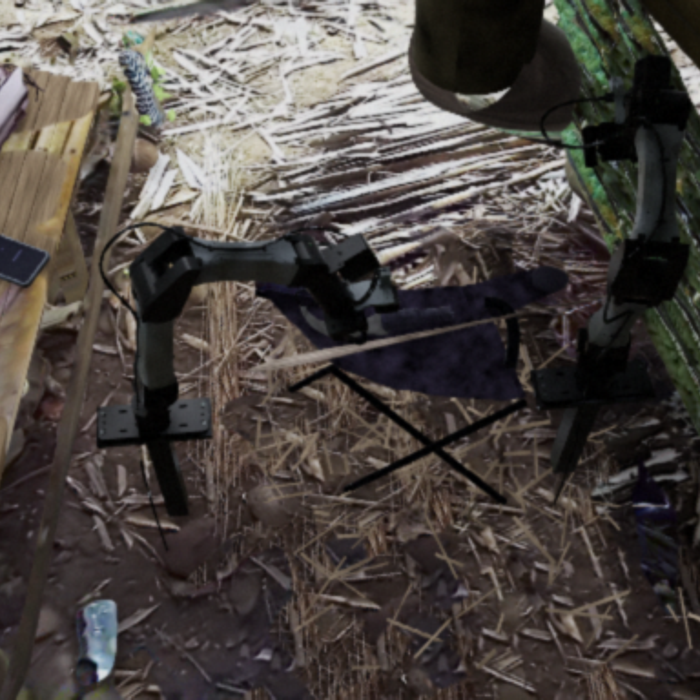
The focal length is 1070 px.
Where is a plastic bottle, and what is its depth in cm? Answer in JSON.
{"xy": [102, 618], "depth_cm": 213.4}
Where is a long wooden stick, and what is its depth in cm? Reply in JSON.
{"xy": [299, 358], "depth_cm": 195.7}
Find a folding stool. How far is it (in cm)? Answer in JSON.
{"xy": [460, 361], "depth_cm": 198.4}
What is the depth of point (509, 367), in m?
1.930
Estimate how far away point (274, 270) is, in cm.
166.6
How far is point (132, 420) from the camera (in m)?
1.938
